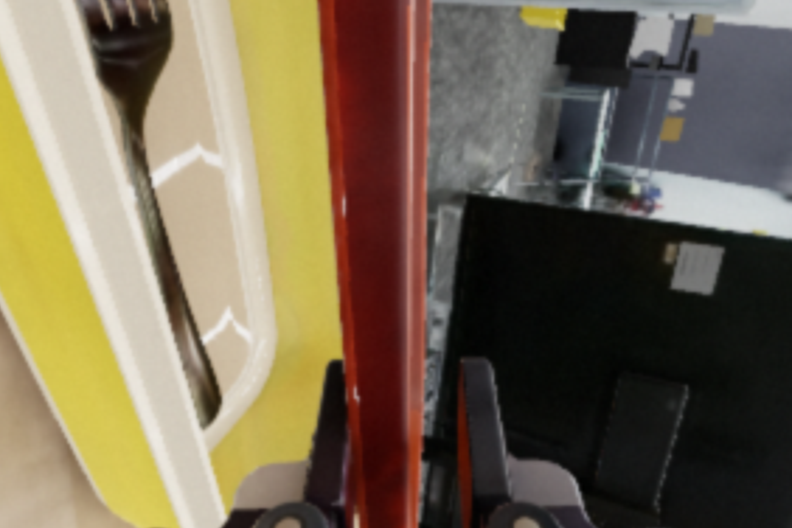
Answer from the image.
### How much reach is still needed along the approach axis to get level with the metal fork located at <122, 71>? I need it in mm. Just the number.
55

### How far left or right should I steer the arm to line up with the metal fork located at <122, 71>? I need it in mm. Just the number. Count right as positive.
-75

